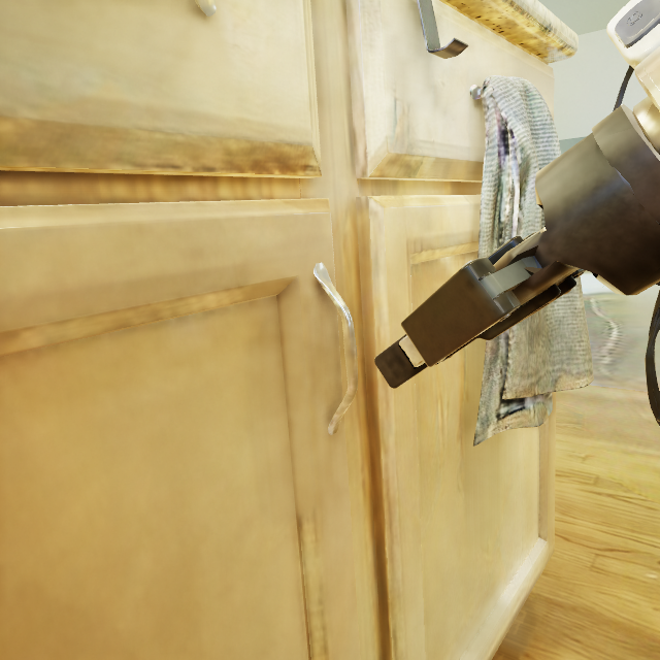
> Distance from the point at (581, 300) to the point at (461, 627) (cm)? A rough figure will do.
39 centimetres
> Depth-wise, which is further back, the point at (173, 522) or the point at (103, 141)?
the point at (173, 522)
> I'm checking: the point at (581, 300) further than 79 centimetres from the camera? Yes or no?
no
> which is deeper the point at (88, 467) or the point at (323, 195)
the point at (323, 195)
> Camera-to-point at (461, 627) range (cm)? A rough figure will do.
63 centimetres
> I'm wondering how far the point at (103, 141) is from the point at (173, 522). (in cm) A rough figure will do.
19 centimetres
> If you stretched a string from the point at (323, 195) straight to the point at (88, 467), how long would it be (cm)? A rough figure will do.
24 centimetres
